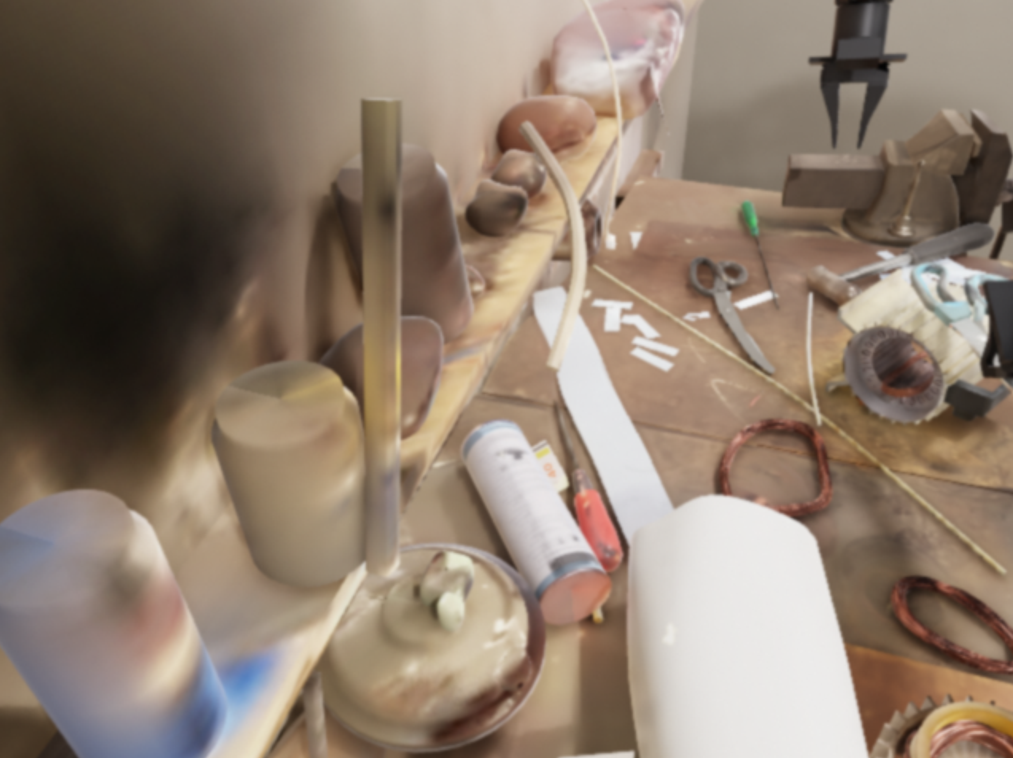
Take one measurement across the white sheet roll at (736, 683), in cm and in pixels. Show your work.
Physical size ≈ 14.4 cm
Edges: (631, 703), (847, 663)
Size in the image = √((847 − 631)² + (703 − 663)²) = 220 px
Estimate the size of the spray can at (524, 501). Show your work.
Physical size ≈ 21.4 cm
Edges: (482, 422), (586, 616)
Size in the image = √((586 − 482)² + (616 − 422)²) = 220 px
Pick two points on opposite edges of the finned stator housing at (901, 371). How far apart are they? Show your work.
Physical size ≈ 14.4 cm
Edges: (843, 306), (939, 414)
Size in the image = √((939 − 843)² + (414 − 306)²) = 144 px
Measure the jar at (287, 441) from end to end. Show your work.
Physical size ≈ 12.8 cm
Edges: (285, 360), (293, 586)
Size in the image = √((293 − 285)² + (586 − 360)²) = 226 px
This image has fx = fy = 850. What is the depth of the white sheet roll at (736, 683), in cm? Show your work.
Distance from the camera = focal length × physical size / size in the image = 850 × 14.4 / 220 = 55.6 cm
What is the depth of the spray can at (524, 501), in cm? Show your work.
Distance from the camera = focal length × physical size / size in the image = 850 × 21.4 / 220 = 82.7 cm
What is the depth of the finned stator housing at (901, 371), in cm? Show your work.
Distance from the camera = focal length × physical size / size in the image = 850 × 14.4 / 144 = 85.0 cm
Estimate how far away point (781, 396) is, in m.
0.953
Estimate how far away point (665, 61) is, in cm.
102.5
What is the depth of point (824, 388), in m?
0.959
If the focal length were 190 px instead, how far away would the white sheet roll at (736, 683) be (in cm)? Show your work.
Distance from the camera = focal length × physical size / size in the image = 190 × 14.4 / 220 = 12.4 cm
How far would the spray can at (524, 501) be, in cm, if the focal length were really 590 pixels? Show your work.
Distance from the camera = focal length × physical size / size in the image = 590 × 21.4 / 220 = 57.4 cm
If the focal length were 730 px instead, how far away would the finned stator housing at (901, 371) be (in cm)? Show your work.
Distance from the camera = focal length × physical size / size in the image = 730 × 14.4 / 144 = 73.0 cm
